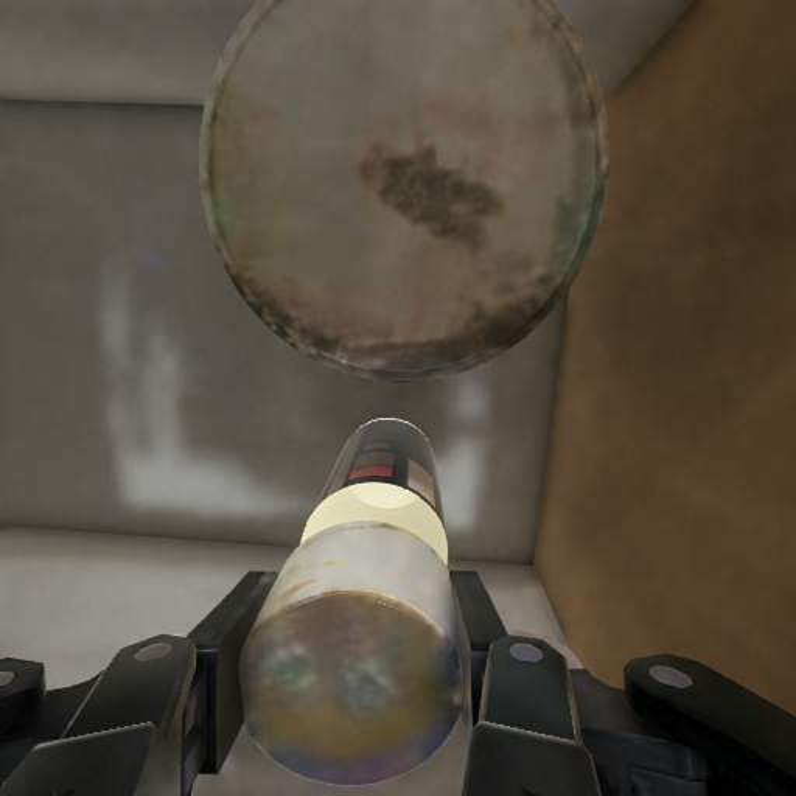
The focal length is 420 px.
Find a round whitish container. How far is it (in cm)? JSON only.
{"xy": [457, 190], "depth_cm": 8.8}
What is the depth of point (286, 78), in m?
0.085
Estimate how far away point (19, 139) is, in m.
0.219
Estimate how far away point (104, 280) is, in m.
0.232
